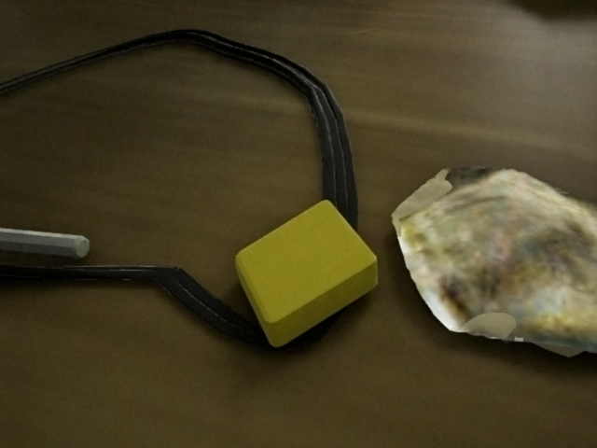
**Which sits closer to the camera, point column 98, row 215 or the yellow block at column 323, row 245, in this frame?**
yellow block at column 323, row 245

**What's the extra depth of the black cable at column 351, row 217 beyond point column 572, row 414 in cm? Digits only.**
5.3

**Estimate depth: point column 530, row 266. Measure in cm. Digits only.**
13.8

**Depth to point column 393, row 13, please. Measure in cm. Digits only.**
31.9

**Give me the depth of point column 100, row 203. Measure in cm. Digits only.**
18.2

